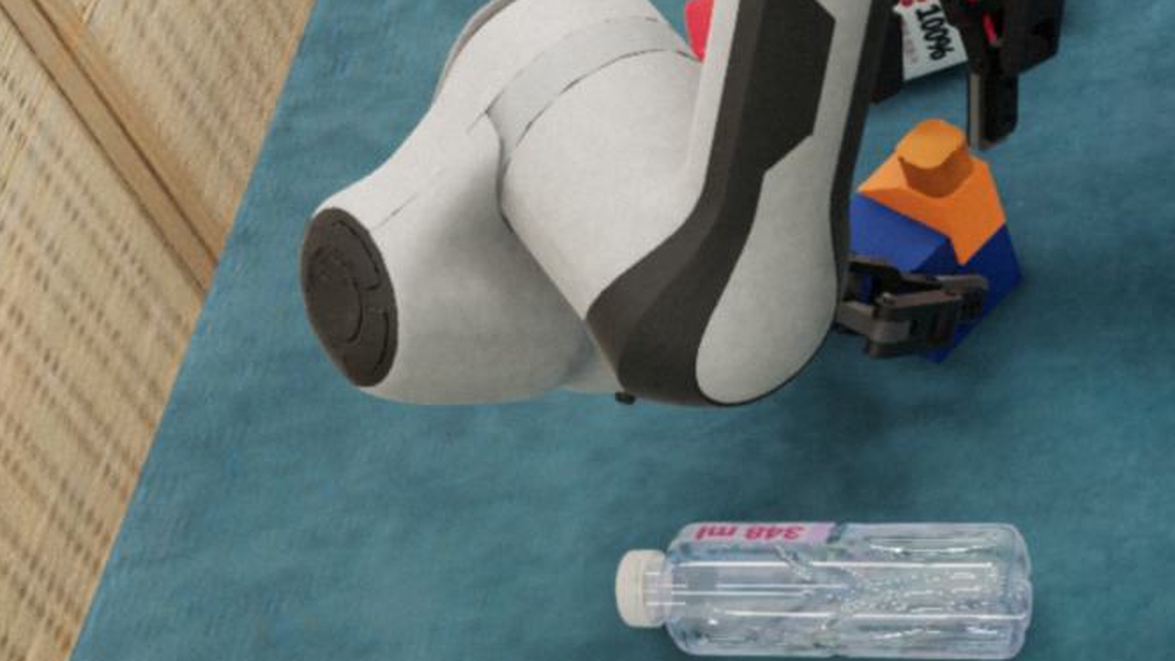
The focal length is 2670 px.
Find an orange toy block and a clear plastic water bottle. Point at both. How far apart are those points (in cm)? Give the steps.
Orange toy block: at (933, 170), depth: about 120.4 cm
Clear plastic water bottle: at (753, 569), depth: about 114.7 cm
Gap across the image: about 19.8 cm
Depth gap = 120.4 - 114.7 = 5.7 cm
Straight-line distance = sqrt(gap across the image^2 + depth gap^2) = sqrt(19.8^2 + 5.7^2) = 20.6 cm
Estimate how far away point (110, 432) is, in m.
1.832
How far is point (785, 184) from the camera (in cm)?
93.2
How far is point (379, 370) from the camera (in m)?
1.016
